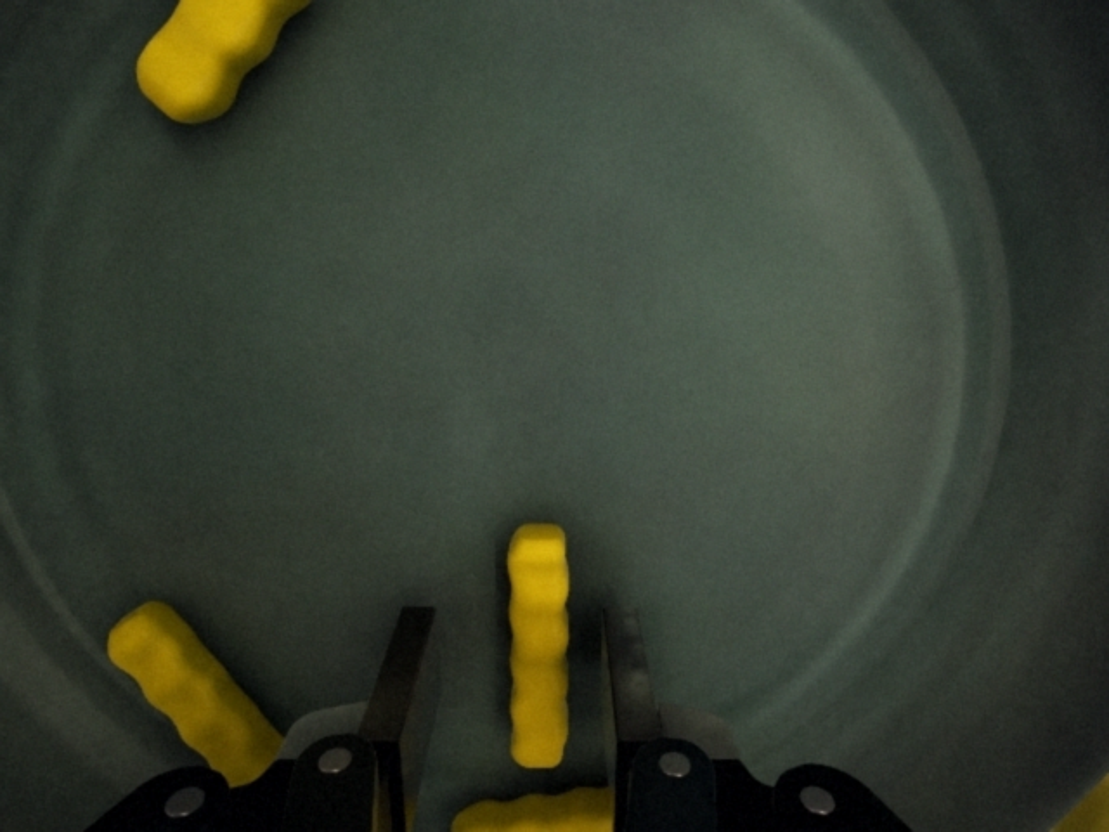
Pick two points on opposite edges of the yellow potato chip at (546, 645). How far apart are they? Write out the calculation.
Physical size ≈ 1.1 cm
Edge pixels: (511, 645), (566, 645)
Size in pixels = 566 - 511 = 55 px
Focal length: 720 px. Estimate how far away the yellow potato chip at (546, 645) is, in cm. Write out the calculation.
Depth = focal length × physical size / size in pixels = 720 × 1.1 / 55 = 14.4 cm
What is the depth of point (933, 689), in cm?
15.0
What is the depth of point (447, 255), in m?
0.130
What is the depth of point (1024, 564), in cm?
14.1
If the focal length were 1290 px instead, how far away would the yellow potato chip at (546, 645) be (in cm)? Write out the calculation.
Depth = focal length × physical size / size in pixels = 1290 × 1.1 / 55 = 25.8 cm
